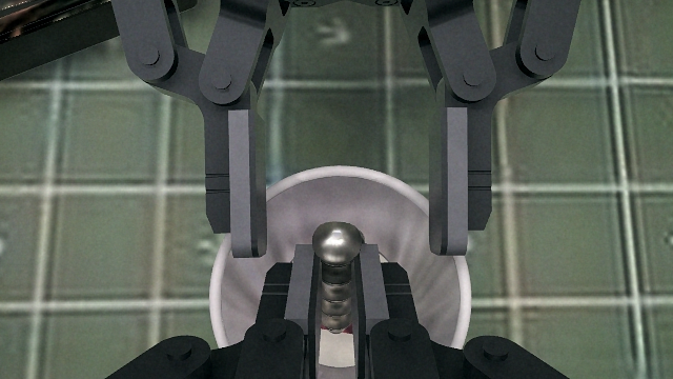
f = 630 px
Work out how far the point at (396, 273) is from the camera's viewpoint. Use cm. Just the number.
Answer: 16.0
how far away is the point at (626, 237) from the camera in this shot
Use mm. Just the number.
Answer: 266
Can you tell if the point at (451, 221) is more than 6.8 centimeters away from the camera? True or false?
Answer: True
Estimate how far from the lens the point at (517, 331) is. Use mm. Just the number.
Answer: 258
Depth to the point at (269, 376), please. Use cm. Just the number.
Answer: 11.7
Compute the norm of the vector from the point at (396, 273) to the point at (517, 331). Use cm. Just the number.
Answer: 12.0
